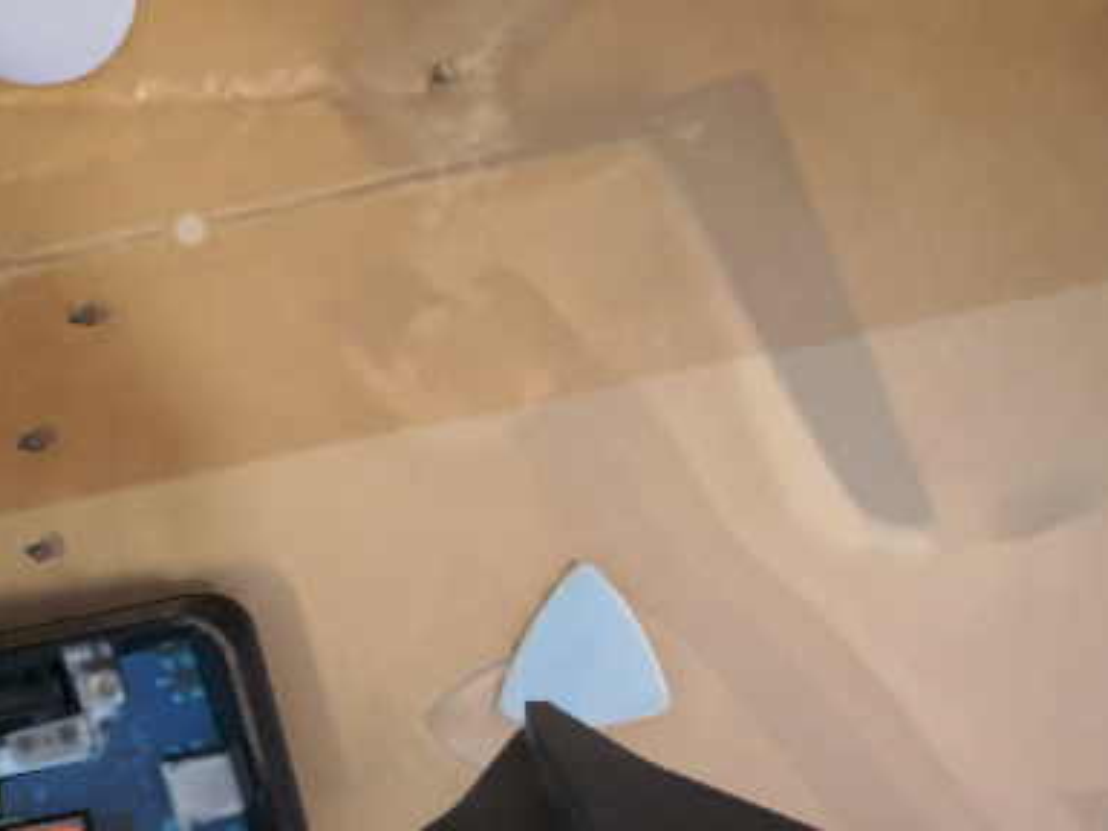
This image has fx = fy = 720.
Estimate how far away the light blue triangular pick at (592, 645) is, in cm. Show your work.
True size ~ 3.0 cm
Endpoints: (508, 674), (643, 629)
Size in the image = sqrt((643 - 508)**2 + (674 - 629)**2) = 142 px
Depth = focal length * true size / size in the image = 720 * 3.0 / 142 = 15.2 cm
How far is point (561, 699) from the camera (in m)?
0.155
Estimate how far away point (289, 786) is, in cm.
15.1
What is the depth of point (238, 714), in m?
0.145
